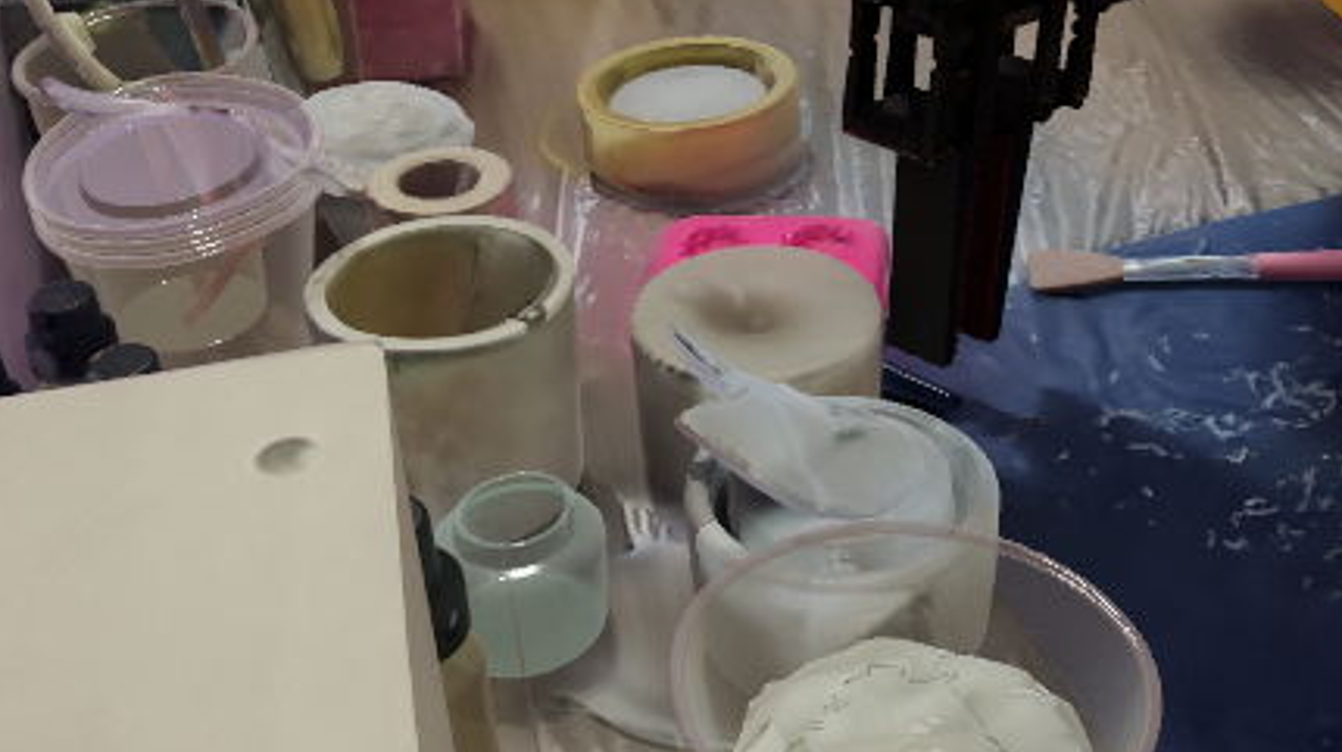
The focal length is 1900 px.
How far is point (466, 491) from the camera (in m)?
0.553
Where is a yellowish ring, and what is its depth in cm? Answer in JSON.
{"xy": [710, 163], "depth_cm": 73.9}
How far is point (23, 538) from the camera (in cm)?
29.1
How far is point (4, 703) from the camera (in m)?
0.261
